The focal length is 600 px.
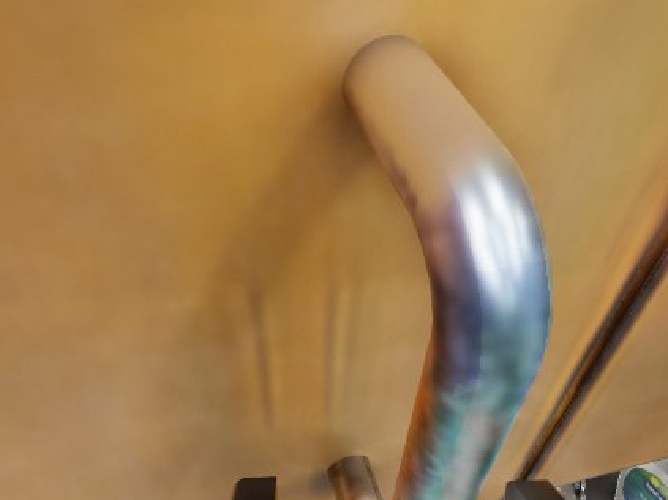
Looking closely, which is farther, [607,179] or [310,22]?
[607,179]

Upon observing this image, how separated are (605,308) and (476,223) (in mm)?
83

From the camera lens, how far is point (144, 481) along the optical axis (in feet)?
0.380

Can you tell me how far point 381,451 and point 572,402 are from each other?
4.8 centimetres

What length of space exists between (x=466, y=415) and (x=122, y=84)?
0.047 m

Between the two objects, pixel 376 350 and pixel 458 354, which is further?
pixel 376 350

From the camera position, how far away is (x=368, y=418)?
123 mm

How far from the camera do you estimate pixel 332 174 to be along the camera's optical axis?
0.251ft

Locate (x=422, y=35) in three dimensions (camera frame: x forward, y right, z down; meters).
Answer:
(0.067, 0.009, -0.023)

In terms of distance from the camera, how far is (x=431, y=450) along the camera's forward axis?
0.062m

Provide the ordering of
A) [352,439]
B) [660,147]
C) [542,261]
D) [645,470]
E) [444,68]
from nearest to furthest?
[542,261] < [444,68] < [660,147] < [352,439] < [645,470]

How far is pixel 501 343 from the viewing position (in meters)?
0.049

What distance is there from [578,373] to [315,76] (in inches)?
3.96

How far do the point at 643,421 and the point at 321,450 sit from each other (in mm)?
96

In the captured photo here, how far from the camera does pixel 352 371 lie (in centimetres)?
10.9

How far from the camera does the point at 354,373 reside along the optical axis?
0.110m

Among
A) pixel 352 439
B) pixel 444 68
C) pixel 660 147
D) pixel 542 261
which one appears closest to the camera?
pixel 542 261

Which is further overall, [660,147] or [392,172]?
[660,147]

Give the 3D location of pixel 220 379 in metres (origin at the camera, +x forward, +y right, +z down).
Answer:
(0.099, -0.019, 0.022)

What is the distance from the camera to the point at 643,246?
10.8 centimetres

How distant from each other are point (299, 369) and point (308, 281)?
22 millimetres

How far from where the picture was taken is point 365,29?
65mm

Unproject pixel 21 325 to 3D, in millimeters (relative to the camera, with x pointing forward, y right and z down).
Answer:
(78, -43, 10)
